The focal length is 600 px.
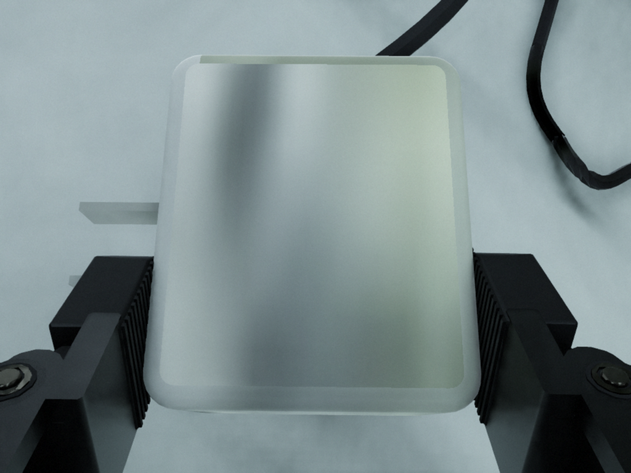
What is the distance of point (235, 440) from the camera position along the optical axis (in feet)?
0.52

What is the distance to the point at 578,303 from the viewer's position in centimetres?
17.2

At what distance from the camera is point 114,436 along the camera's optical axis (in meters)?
0.07

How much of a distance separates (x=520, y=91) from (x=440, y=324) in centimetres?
14.0

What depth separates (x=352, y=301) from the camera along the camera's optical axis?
0.08 metres

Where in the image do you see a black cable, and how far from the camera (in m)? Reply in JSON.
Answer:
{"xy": [532, 82], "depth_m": 0.193}

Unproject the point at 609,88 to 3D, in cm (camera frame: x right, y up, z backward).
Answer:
(9.7, 4.9, -19.6)

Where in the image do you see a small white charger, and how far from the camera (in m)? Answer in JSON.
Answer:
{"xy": [304, 205], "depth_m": 0.085}

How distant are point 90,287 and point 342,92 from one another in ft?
0.15

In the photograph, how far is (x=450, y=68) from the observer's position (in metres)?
0.09

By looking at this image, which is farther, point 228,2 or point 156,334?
point 228,2

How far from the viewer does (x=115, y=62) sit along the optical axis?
19.9cm

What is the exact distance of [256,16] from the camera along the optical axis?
20.5 centimetres

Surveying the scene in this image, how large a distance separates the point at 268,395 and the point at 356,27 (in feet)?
0.52

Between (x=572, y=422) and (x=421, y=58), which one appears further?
(x=421, y=58)

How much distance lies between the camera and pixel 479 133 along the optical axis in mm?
190

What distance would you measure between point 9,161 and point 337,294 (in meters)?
0.15

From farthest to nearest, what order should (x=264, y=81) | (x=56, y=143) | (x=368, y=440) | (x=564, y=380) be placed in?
(x=56, y=143), (x=368, y=440), (x=264, y=81), (x=564, y=380)

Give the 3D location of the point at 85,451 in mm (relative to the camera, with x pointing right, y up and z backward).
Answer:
(-24, -23, -63)
